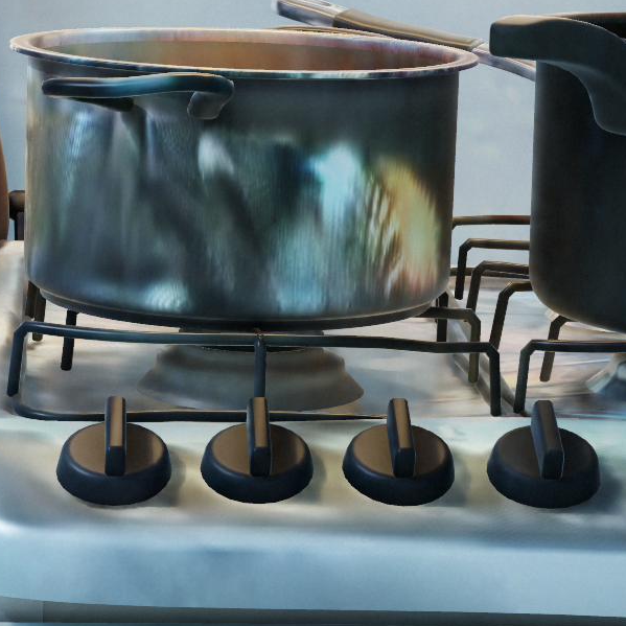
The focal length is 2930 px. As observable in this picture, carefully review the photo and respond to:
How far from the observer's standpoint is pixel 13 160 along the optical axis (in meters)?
1.78

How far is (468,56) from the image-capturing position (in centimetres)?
136.2

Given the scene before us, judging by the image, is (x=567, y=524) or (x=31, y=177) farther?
(x=31, y=177)

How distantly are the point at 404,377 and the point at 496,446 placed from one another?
21.5cm

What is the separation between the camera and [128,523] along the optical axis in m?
1.20

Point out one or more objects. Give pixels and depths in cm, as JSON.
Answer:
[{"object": "burner knob", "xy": [252, 448], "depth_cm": 119.9}, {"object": "pan support", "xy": [17, 367], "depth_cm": 130.1}, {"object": "steel pot", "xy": [326, 171], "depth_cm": 128.3}]

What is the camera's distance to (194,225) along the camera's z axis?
1.28m

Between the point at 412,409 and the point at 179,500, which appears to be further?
the point at 412,409

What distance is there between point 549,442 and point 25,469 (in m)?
0.22

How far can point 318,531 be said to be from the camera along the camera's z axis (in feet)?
3.92

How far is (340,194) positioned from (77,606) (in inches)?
8.52

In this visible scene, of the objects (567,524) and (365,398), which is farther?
(365,398)

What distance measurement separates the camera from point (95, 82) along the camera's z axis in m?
1.22

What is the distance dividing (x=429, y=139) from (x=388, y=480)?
0.614ft

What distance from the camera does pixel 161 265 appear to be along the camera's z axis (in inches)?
50.66

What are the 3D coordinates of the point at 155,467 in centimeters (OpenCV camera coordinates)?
(-6.5, 6.4, 120.6)

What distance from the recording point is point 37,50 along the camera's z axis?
1.31 m

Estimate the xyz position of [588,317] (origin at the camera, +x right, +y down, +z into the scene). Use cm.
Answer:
(12.4, 0.2, 132.1)
